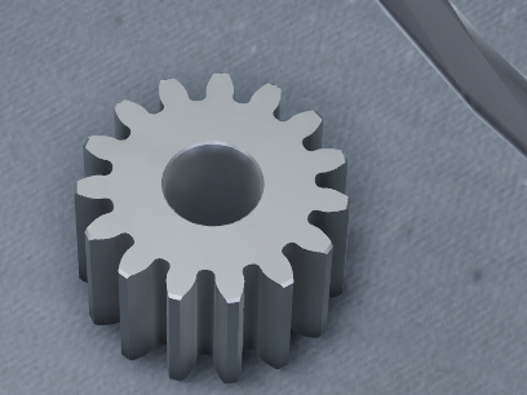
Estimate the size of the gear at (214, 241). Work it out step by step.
Physical span ≈ 4.4 cm
Endpoints: (206, 97), (223, 381)
Apparent span = √((223 - 206)² + (381 - 97)²) = 285 px
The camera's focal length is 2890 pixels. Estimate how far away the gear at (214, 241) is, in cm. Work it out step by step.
Distance from the camera = focal length · physical span / apparent span = 2890 · 4.4 / 285 = 44.6 cm
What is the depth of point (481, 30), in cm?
48.9
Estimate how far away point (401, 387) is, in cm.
45.2
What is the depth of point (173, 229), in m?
0.438
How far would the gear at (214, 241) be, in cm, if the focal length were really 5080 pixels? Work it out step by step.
Distance from the camera = focal length · physical span / apparent span = 5080 · 4.4 / 285 = 78.4 cm
